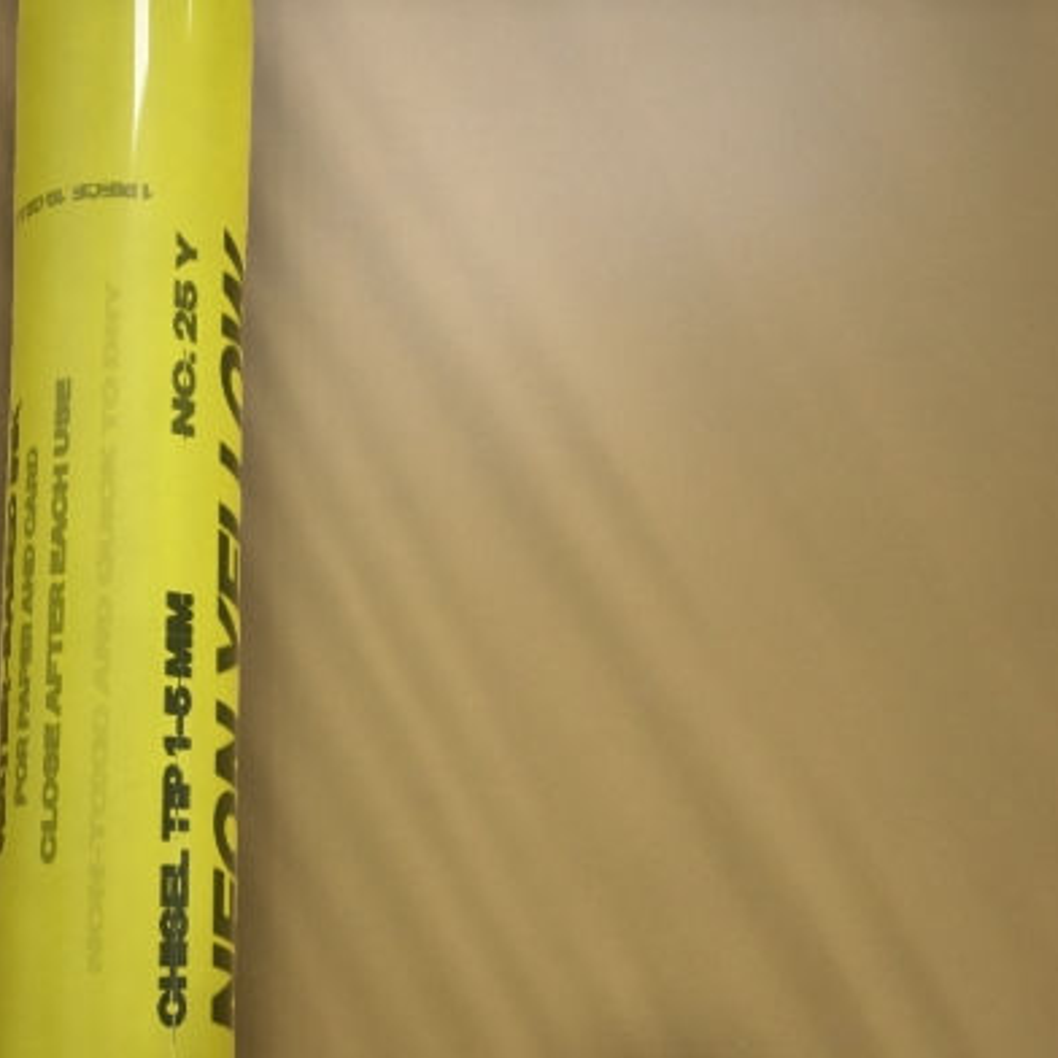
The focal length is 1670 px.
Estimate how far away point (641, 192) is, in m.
0.137
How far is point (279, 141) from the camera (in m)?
0.137
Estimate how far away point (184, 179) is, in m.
0.118
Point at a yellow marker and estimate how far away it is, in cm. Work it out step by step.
Pixel: (125, 506)
Opposite edges: (2, 624), (239, 629)
Size in the image = √((239 - 2)² + (629 - 624)²) = 237 px
Real size ≈ 1.6 cm
Distance from the camera = focal length · real size / size in the image = 1670 · 1.6 / 237 = 11.3 cm
